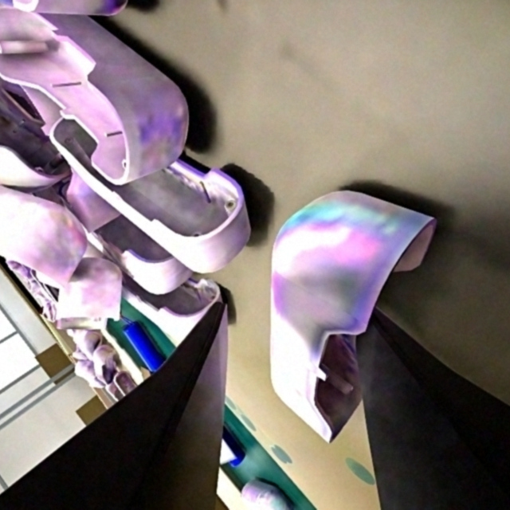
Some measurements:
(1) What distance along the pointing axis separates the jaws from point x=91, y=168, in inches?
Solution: Around 3.2 in to go.
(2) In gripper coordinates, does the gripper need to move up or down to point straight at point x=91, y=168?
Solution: It's up.
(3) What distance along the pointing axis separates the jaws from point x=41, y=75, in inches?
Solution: Around 2.8 in to go.
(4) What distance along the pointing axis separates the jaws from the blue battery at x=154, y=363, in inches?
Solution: Around 11.3 in to go.
